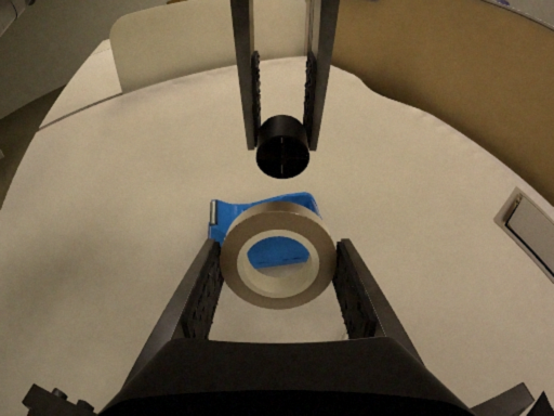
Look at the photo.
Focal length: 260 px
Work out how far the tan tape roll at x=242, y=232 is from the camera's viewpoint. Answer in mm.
Approximately 106 millimeters.
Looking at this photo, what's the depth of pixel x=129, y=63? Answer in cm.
Its depth is about 49.3 centimeters.
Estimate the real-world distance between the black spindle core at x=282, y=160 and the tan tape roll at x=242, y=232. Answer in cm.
They're about 4.2 centimeters apart.
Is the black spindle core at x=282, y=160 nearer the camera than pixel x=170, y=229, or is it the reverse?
The black spindle core at x=282, y=160 is closest.
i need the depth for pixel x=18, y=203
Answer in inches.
Around 10.6 inches.
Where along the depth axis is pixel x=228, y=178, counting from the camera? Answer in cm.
29.6 centimeters.
